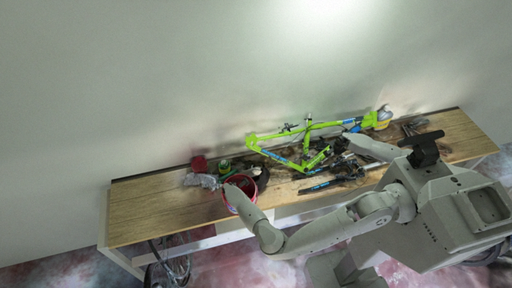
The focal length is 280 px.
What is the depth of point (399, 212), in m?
1.076
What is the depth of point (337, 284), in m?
2.129
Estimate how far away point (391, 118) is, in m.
2.074
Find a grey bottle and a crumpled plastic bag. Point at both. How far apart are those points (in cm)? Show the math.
Grey bottle: at (383, 123), depth ≈ 209.2 cm
Crumpled plastic bag: at (200, 178), depth ≈ 184.1 cm
Gap across the image ≈ 135.3 cm
Depth gap = 209.2 - 184.1 = 25.1 cm
Distance = sqrt(gap across the image^2 + depth gap^2) = sqrt(135.3^2 + 25.1^2) = 137.6 cm
